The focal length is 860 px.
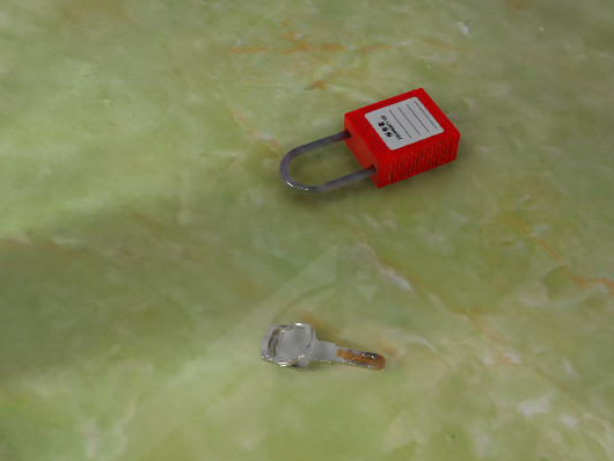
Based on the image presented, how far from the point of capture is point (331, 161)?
1.421 feet

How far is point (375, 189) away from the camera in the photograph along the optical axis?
421mm

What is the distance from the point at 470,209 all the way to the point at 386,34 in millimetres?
136

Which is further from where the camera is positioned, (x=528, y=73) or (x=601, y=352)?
(x=528, y=73)

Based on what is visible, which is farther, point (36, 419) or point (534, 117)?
point (534, 117)

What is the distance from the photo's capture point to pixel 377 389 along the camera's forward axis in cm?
35.3

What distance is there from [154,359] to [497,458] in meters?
0.145

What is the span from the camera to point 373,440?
1.112 feet

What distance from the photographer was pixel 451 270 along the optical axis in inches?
15.38

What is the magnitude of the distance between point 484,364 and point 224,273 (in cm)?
12.2

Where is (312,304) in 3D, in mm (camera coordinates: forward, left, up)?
(380, -2, -32)

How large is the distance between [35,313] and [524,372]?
21.1 centimetres

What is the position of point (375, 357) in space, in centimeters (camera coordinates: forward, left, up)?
(35.9, -2.9, -5.3)

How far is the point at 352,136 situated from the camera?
1.397 ft

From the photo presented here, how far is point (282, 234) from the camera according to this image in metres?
0.404

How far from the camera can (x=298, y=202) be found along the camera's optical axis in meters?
0.416
